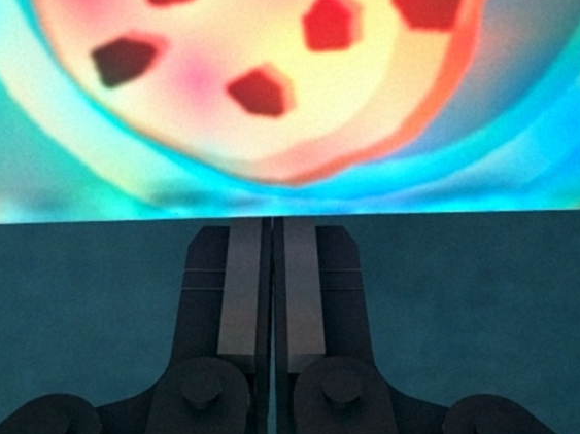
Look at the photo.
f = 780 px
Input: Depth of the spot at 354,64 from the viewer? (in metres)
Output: Roughly 0.108 m
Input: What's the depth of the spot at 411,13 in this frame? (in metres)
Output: Roughly 0.106 m
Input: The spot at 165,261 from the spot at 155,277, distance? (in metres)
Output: Roughly 0.007 m
